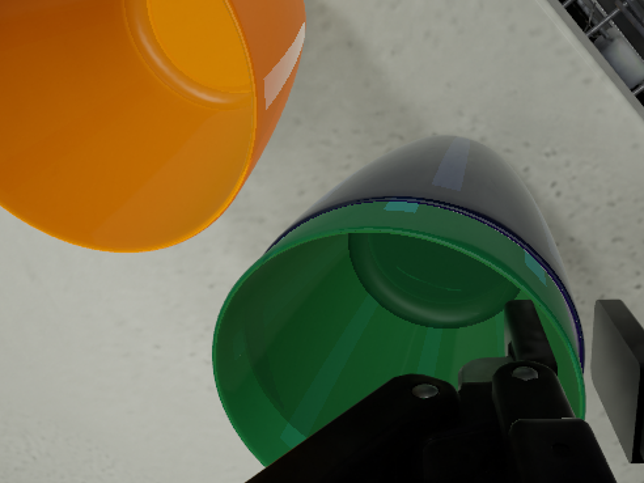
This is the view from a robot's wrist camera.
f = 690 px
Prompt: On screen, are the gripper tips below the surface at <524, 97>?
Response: Yes

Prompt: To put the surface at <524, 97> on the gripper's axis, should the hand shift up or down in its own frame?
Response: up

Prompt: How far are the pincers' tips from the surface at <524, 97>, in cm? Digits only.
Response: 7.3

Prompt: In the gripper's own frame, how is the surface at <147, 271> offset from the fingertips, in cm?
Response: left 13.8; down 1.5; forward 8.2

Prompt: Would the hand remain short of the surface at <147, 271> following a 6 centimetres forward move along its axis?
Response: Yes

